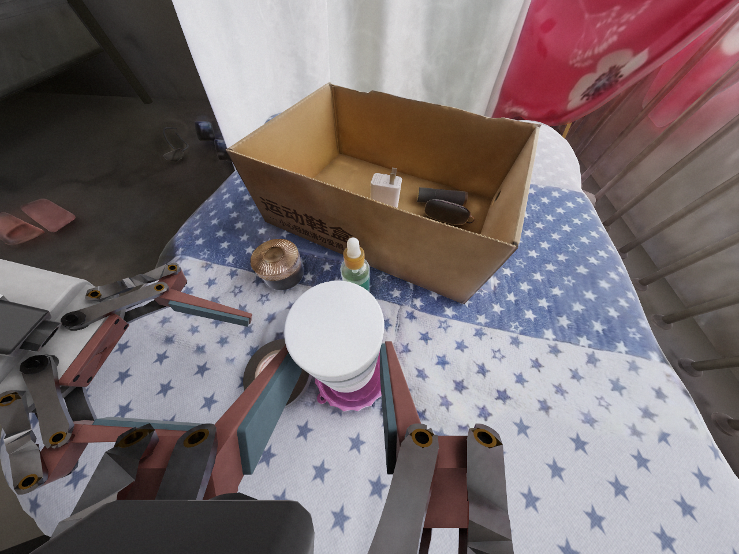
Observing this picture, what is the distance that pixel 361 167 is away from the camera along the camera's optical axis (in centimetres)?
39.4

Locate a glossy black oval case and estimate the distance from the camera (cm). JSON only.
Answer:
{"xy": [454, 216], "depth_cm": 30.7}

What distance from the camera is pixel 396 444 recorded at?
74mm

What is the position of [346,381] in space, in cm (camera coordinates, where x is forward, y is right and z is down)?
(11.5, -1.2, 5.4)

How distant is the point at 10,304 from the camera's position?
113mm

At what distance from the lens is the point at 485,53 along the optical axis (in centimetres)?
79.0

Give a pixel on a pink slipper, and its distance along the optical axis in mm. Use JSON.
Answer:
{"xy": [14, 231], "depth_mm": 853}

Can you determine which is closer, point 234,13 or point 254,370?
point 254,370

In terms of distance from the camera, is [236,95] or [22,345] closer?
[22,345]

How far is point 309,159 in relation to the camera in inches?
13.77

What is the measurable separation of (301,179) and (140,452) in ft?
0.692

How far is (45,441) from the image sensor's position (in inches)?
4.77

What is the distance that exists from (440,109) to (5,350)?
0.419m

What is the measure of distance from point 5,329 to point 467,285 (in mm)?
307

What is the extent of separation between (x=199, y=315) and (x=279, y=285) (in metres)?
0.079

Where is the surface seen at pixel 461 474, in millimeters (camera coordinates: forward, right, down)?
(61, 25, 55)

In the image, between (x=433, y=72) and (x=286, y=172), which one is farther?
(x=433, y=72)

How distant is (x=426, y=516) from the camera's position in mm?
64

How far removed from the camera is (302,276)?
0.273 metres
